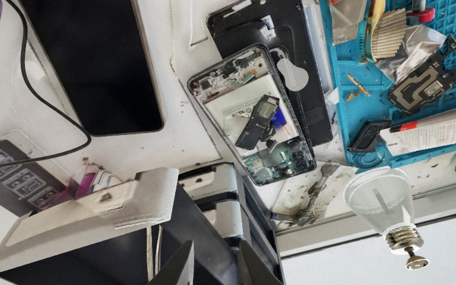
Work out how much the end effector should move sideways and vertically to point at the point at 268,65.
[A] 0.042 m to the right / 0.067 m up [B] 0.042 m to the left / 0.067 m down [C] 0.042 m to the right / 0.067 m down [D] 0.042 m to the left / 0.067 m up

A

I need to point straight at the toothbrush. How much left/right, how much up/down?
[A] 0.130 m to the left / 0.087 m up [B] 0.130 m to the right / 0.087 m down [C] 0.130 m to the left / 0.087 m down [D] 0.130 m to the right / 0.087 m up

D

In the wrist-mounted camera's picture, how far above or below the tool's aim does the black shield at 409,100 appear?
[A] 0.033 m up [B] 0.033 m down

A

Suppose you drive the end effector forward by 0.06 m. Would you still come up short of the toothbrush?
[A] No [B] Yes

B

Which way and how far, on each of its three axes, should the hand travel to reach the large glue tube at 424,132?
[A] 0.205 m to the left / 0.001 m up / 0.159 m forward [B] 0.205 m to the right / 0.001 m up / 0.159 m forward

B

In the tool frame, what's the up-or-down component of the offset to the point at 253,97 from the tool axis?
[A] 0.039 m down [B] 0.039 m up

B

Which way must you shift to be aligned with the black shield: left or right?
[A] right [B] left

A

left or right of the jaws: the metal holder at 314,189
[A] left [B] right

B

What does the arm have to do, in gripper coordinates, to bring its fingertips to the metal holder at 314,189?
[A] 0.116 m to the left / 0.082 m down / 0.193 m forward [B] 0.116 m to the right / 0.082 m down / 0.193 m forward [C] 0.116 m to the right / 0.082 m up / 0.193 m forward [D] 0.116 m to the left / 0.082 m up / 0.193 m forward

B

